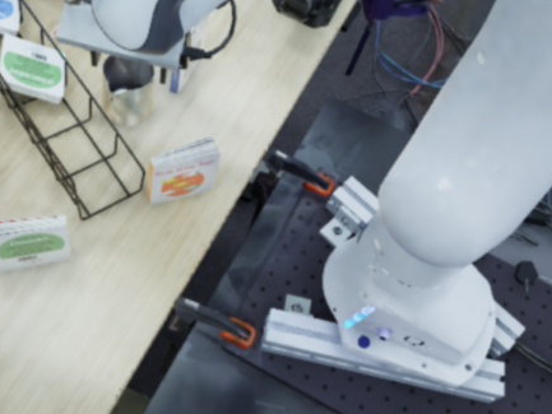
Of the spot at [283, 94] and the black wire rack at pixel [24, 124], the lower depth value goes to the black wire rack at pixel [24, 124].
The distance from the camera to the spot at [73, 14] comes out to 0.741 m.
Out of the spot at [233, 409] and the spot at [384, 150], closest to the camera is the spot at [233, 409].
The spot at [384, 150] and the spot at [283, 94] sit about 0.176 m from each other.
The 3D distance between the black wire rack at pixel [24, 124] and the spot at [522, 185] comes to 0.643 m.
